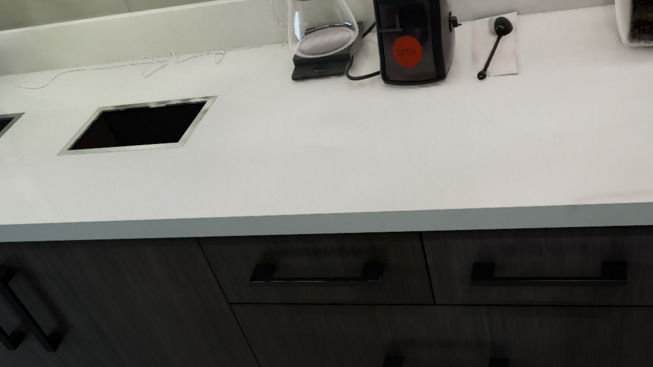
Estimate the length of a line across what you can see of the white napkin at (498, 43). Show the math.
Real size ≈ 8.6 cm
Endpoints: (472, 44), (517, 43)
Apparent size = √((517 - 472)² + (44 - 43)²) = 45 px
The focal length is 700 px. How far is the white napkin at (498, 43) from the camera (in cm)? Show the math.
Depth = focal length · real size / apparent size = 700 · 8.6 / 45 = 133.8 cm
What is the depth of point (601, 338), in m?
1.12
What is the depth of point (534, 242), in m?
1.01
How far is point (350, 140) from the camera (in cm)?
117.2
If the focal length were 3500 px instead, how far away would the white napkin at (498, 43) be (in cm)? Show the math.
Depth = focal length · real size / apparent size = 3500 · 8.6 / 45 = 668.9 cm
